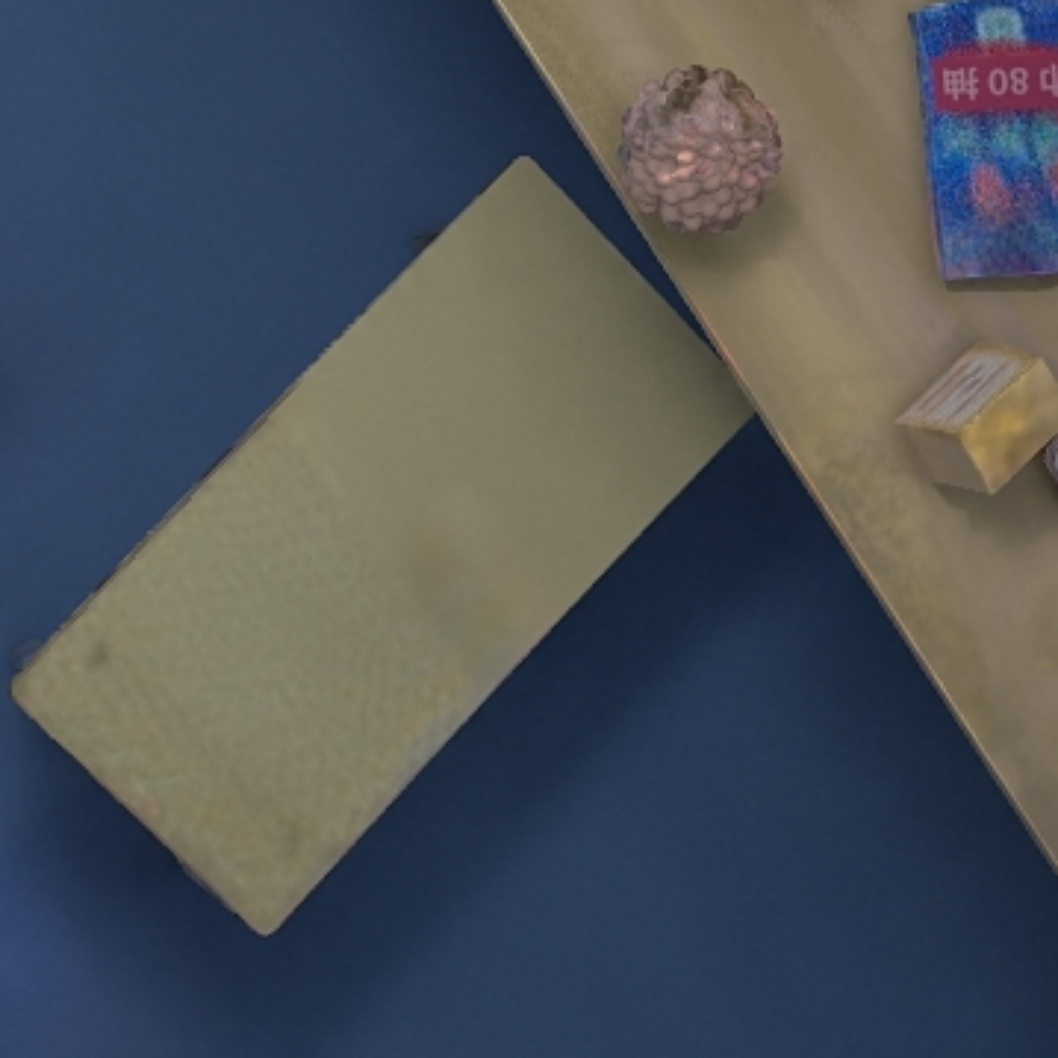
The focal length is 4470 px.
What's the physical length of the bench at (322,561)?

62 centimeters

Compared to 64 centimeters, is the bench at (322,561) wider? Answer yes or no.

no

the potted flowers, width

12 centimeters

Need depth of the bench at (322,561) from the camera.

374 centimeters

